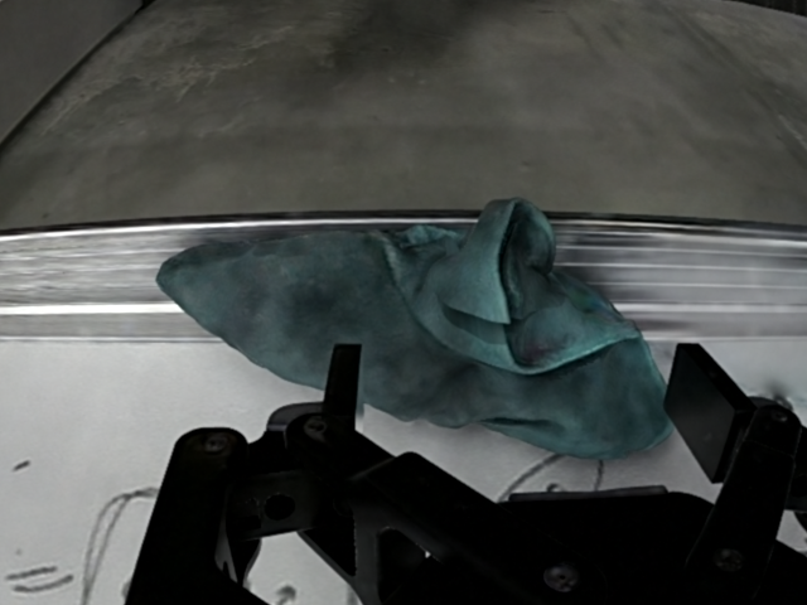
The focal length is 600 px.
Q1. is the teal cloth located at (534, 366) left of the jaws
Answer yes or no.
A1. No

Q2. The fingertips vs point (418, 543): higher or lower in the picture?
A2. The fingertips are higher in the picture.

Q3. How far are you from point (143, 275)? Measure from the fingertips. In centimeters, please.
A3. Roughly 24 cm.

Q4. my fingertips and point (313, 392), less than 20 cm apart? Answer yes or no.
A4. Yes

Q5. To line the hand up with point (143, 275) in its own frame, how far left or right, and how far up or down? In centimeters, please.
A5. In the gripper frame, pointing the fingers straight at point (143, 275) calls for a shift of 18 cm left and 3 cm down.

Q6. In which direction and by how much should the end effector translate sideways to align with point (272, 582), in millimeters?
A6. Roughly 84 mm left for point (272, 582).

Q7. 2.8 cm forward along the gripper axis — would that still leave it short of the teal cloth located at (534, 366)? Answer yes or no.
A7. Yes

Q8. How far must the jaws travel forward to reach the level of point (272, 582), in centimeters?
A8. About 2 cm, forward only.

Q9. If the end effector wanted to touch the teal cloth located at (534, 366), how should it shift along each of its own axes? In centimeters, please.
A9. It's 2 cm right, 3 cm down and 6 cm forward in the gripper's frame.

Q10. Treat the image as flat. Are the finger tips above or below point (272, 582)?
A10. The finger tips appear above point (272, 582) in the image.

